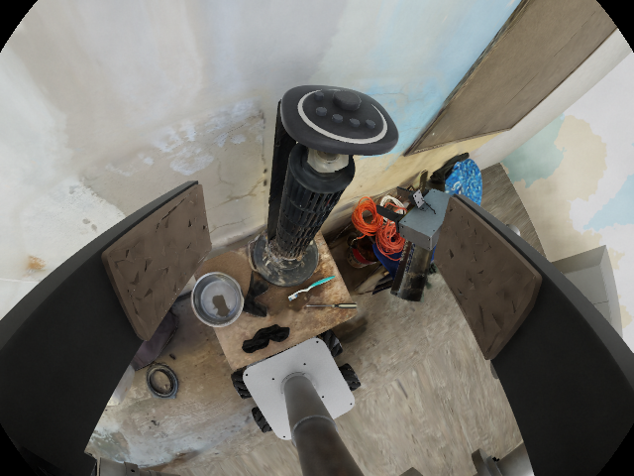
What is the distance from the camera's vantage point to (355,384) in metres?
1.332

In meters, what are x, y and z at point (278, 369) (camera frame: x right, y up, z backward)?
(-0.200, -0.688, -1.194)

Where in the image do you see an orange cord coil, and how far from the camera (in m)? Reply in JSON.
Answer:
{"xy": [355, 220], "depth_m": 1.174}

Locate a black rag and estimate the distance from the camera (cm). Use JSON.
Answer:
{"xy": [261, 284], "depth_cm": 85.3}

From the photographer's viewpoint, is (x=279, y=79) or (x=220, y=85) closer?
(x=220, y=85)

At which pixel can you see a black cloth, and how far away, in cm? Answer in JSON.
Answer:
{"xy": [267, 335], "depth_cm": 81.3}

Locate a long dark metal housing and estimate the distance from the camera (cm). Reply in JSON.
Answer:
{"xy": [421, 261], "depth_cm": 114.8}

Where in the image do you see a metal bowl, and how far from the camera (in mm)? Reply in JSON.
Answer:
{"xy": [207, 296], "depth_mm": 817}

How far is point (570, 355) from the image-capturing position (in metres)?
0.023

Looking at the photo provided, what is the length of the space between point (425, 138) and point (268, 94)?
668 millimetres

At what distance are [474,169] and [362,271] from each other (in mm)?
1030

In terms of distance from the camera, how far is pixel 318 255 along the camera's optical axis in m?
0.916

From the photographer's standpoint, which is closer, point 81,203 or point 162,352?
point 81,203

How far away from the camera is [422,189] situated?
1199 mm

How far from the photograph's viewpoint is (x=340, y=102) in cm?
23.0

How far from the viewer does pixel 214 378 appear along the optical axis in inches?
53.45

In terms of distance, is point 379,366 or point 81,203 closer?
point 81,203

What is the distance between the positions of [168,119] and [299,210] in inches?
10.20

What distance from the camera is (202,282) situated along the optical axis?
0.805 meters

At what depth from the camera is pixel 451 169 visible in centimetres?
135.2

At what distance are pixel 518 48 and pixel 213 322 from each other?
128.8 cm

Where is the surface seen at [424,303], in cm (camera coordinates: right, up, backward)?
(80.6, -49.4, -173.7)
